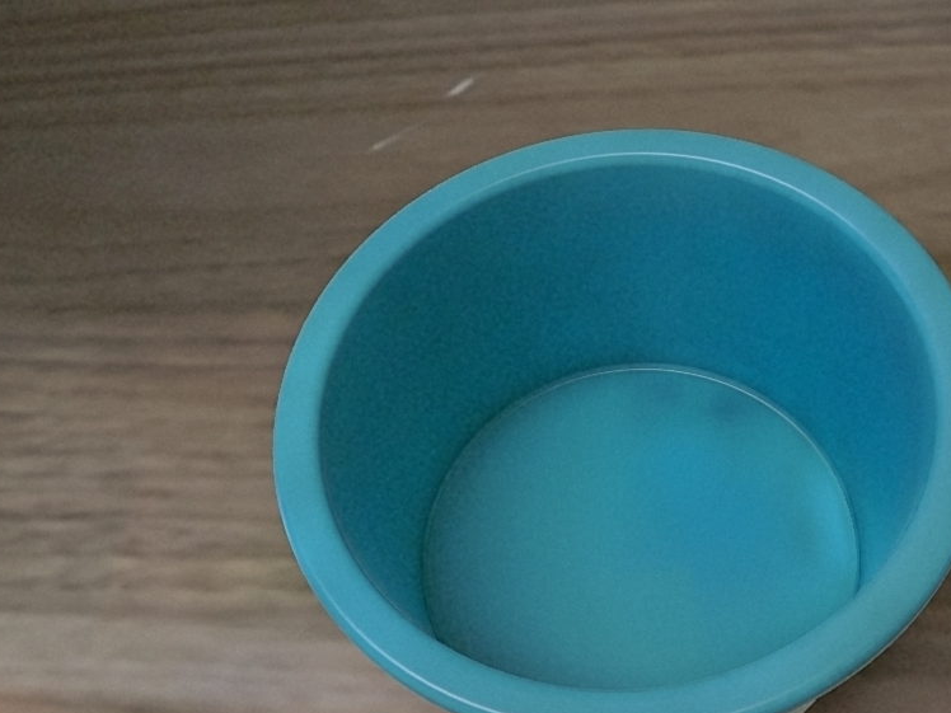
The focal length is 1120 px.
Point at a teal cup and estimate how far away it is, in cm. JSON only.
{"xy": [595, 483], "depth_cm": 15.6}
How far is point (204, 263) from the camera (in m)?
0.192
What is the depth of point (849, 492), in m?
0.149
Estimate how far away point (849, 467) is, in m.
0.146
